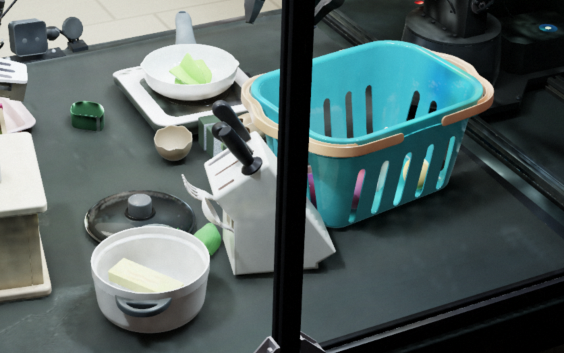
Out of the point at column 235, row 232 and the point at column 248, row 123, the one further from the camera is the point at column 248, row 123.
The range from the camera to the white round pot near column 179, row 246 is 1.35 m.
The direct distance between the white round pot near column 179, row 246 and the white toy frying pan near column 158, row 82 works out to 0.32 m.
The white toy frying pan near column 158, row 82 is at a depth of 1.61 m.
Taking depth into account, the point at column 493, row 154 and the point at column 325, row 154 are 0.33 m apart.
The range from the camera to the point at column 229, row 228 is 1.35 m.
